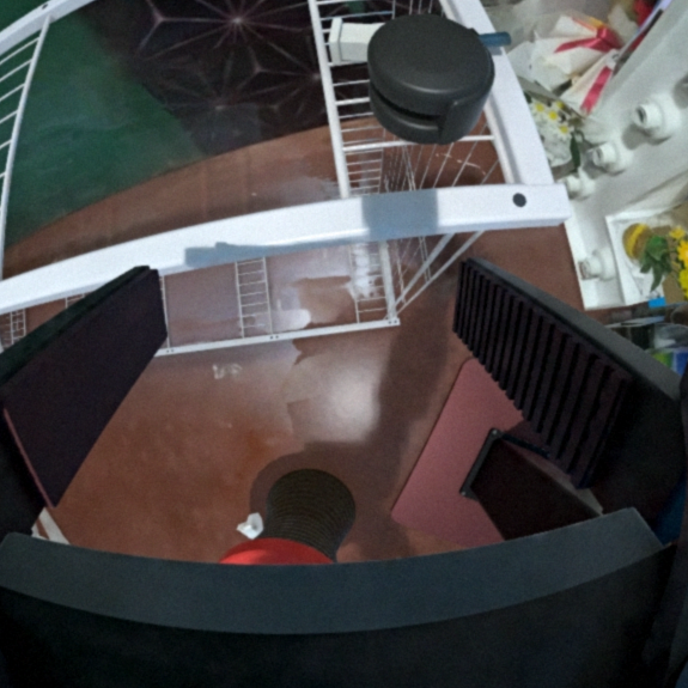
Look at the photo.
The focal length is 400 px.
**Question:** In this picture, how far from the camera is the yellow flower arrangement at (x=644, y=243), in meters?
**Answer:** 0.681 m from the camera.

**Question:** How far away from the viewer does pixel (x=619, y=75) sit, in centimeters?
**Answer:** Approximately 51.5 cm.

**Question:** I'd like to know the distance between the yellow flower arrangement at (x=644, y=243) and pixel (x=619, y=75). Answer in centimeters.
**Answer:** ~35.7 cm

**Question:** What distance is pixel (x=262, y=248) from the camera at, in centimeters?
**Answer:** 16.2 cm.

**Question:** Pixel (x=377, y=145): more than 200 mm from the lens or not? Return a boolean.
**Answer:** False

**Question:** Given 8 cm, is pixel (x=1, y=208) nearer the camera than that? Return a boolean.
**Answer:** False

